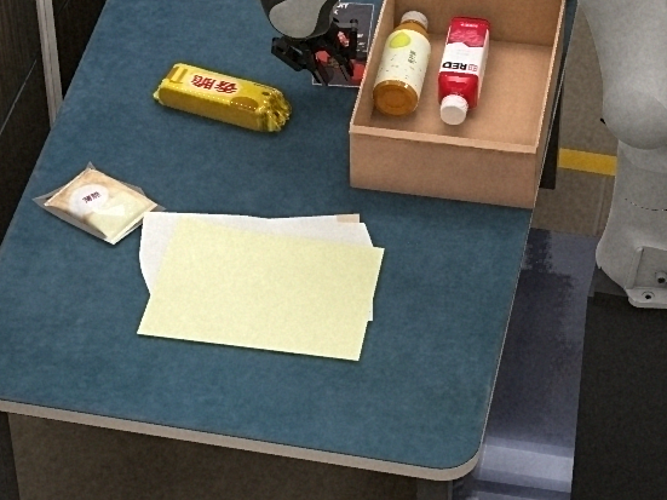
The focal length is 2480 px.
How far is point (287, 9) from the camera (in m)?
3.299
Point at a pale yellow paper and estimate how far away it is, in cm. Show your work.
Location: (229, 293)
Endpoints: (158, 274), (370, 309)
Size in the image = sqrt((370 - 158)^2 + (309 - 274)^2) = 215 px
Real size ≈ 29.2 cm
Depth = focal length * real size / size in the image = 2480 * 29.2 / 215 = 336.8 cm
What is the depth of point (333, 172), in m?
3.506
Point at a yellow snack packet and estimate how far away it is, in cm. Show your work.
Location: (191, 84)
Endpoints: (162, 80), (289, 115)
Size in the image = sqrt((289 - 162)^2 + (115 - 80)^2) = 132 px
Real size ≈ 19.2 cm
Depth = focal length * real size / size in the image = 2480 * 19.2 / 132 = 360.7 cm
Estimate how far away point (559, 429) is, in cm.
373.8
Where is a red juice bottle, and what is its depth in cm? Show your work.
Location: (475, 46)
Endpoints: (443, 58), (485, 66)
Size in the image = sqrt((485 - 443)^2 + (66 - 58)^2) = 43 px
Real size ≈ 6.3 cm
Depth = focal length * real size / size in the image = 2480 * 6.3 / 43 = 363.3 cm
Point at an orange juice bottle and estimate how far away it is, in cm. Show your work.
Location: (412, 51)
Endpoints: (380, 62), (424, 74)
Size in the image = sqrt((424 - 380)^2 + (74 - 62)^2) = 46 px
Real size ≈ 6.7 cm
Depth = focal length * real size / size in the image = 2480 * 6.7 / 46 = 361.2 cm
